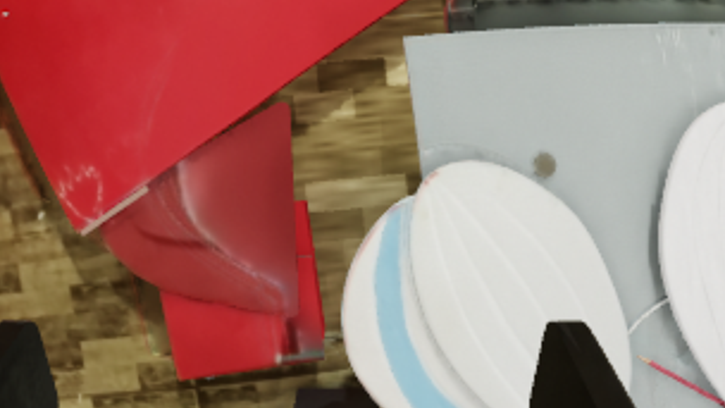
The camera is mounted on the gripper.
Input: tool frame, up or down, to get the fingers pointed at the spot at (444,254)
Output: down
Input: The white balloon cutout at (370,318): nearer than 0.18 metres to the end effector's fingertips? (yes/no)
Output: no
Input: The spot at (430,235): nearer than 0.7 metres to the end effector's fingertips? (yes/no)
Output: yes
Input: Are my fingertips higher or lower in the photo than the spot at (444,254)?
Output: lower
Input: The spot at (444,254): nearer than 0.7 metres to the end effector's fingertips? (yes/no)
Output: yes
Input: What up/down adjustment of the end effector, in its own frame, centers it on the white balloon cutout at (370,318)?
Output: 0.242 metres down
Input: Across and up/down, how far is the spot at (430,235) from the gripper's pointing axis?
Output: 0.091 metres right / 0.169 metres down
